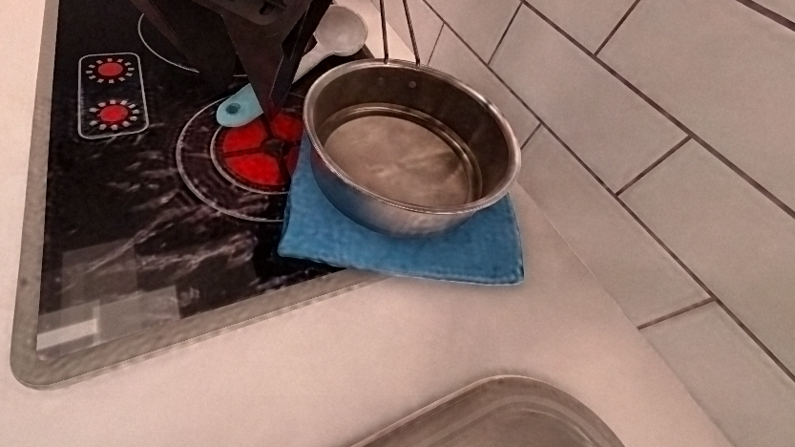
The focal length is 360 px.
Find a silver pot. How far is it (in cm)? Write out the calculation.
Position in the image: (434, 174)
Edge pixels: (341, 65), (467, 221)
Span in the image = sqrt((467 - 341)^2 + (221 - 65)^2) = 201 px
True span: about 9.5 cm
Depth = focal length * true span / span in the image = 360 * 9.5 / 201 = 17.0 cm
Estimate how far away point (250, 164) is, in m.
0.174
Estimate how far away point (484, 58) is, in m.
0.212
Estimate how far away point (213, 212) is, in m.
0.155
